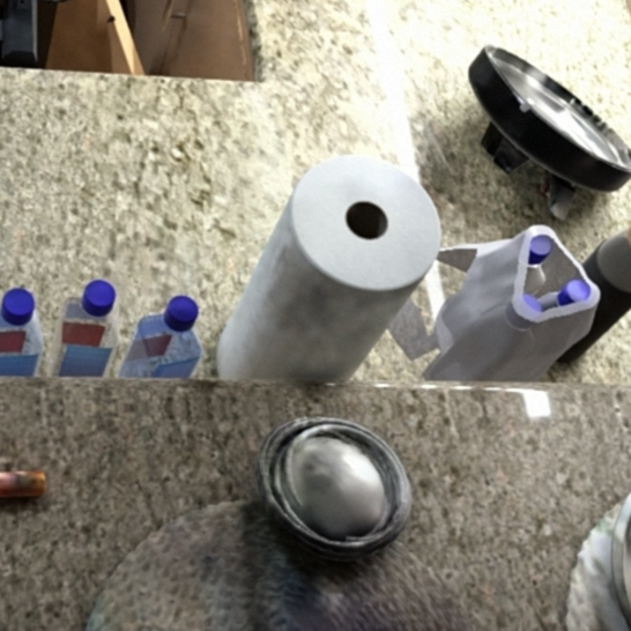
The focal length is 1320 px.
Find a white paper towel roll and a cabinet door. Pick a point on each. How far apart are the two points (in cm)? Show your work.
White paper towel roll: pixel (283, 312), depth ≈ 124.5 cm
Cabinet door: pixel (205, 13), depth ≈ 199.1 cm
Offset in the image plane ≈ 48.0 cm
Depth offset = 199.1 - 124.5 = 74.6 cm
Total distance = √(offset in the image plane² + depth offset²) = √(48.0² + 74.6²) = 88.7 cm
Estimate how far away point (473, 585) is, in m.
1.231
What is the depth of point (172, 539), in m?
1.193
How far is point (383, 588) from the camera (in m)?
1.207
